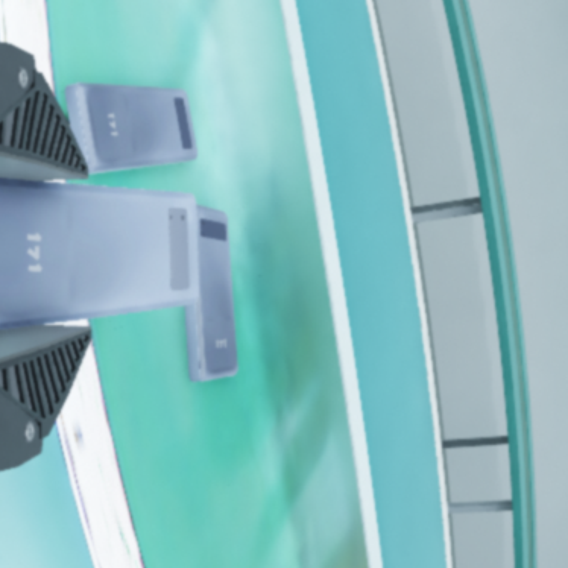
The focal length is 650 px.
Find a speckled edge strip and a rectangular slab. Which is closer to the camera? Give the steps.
Speckled edge strip: at (28, 28), depth ~ 30.0 cm
Rectangular slab: at (47, 268), depth ~ 20.2 cm
Compare the depths: 20.2 < 30.0
Closer: rectangular slab
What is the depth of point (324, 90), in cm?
71.7
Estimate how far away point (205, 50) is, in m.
0.477
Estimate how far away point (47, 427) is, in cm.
16.1
